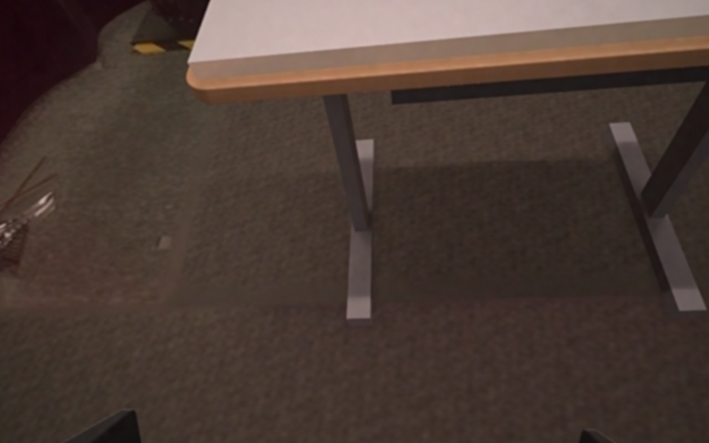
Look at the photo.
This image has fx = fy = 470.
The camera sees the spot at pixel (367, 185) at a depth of 120.0 centimetres.
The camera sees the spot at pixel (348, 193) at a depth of 100.5 centimetres.
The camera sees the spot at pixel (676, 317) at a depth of 94.2 centimetres.
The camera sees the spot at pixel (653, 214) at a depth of 102.7 centimetres.
